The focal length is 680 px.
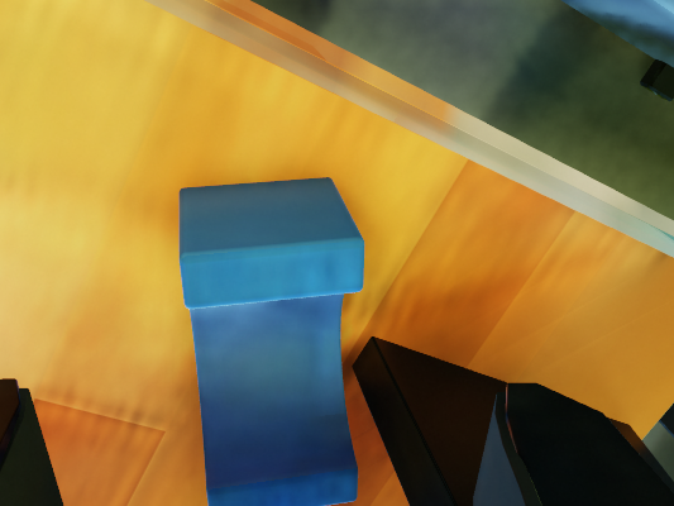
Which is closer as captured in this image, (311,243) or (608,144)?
(311,243)

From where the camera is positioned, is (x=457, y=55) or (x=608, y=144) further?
(x=608, y=144)

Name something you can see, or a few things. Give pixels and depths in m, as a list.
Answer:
- blue block (268, 371): 0.138 m

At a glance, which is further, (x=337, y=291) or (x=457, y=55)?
(x=457, y=55)

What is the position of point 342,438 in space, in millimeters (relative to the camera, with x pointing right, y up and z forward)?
(1, -38, 137)

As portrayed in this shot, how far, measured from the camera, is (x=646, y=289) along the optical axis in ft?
0.54

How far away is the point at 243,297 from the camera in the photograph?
0.358ft

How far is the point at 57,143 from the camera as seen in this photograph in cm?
12.0

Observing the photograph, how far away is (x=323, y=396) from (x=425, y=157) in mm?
53

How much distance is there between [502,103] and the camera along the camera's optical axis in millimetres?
722

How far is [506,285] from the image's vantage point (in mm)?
155

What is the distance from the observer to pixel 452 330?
0.16 meters

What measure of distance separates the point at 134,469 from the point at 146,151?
0.08 metres

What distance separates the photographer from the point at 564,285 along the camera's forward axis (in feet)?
0.52

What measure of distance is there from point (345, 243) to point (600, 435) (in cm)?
5.1

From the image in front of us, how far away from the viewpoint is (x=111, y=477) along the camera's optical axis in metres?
0.16

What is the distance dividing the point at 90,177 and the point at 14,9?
0.03 meters

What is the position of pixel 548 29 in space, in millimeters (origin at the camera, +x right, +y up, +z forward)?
(215, 228, 695)
